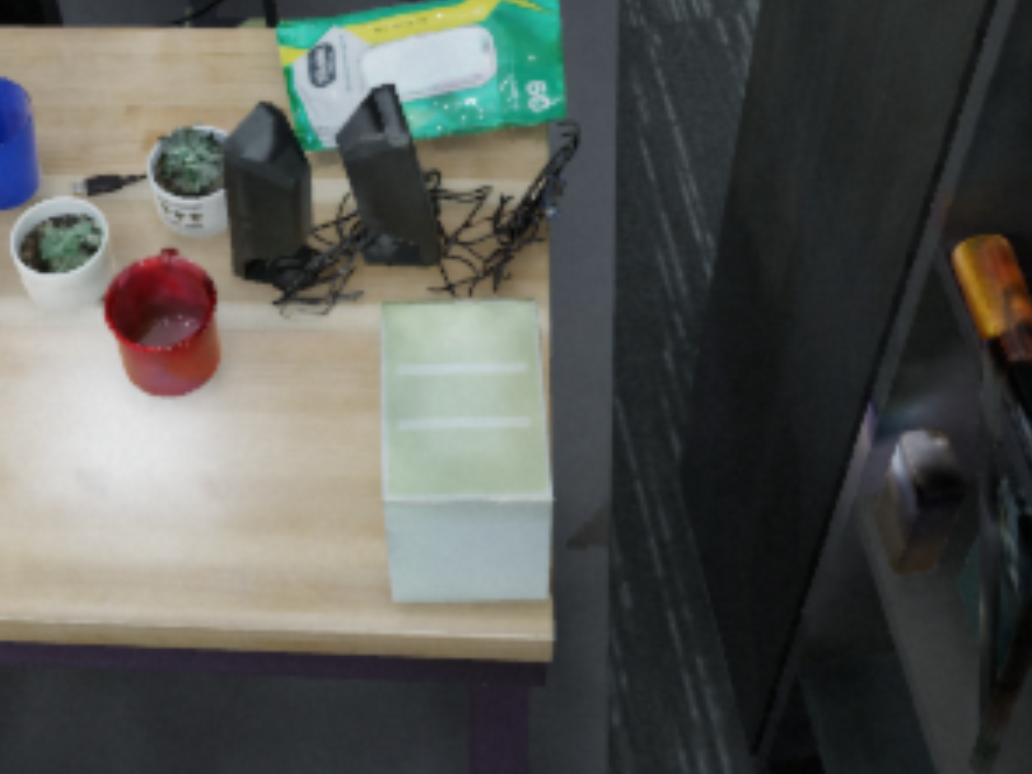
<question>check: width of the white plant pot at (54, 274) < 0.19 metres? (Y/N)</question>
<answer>Y</answer>
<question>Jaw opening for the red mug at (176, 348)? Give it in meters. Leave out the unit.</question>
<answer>0.08</answer>
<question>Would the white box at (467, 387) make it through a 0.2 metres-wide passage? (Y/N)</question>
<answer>Y</answer>
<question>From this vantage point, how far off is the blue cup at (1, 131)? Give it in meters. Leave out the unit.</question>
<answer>1.65</answer>
